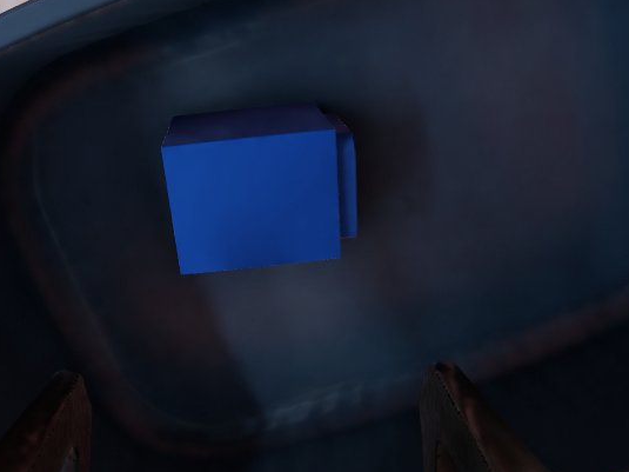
distance camera the surface at [568, 411]
[millimeters] The camera is 173 mm from the surface at [568, 411].
nearer the camera? the blue toy brick at [261, 160] or the surface at [477, 356] The blue toy brick at [261, 160], it seems.
In terms of depth, which comes first from the camera: the surface at [149, 376] or the surface at [394, 14]? The surface at [394, 14].
How far do you reckon the surface at [477, 356] is from the blue toy brick at [261, 160] in millimeters? approx 118 mm
What's the camera's distance to the surface at [207, 327] in millimeters? Approximately 176 mm.
Is the surface at [559, 463] nearer than 80 mm to the camera or not? Return a boolean. false
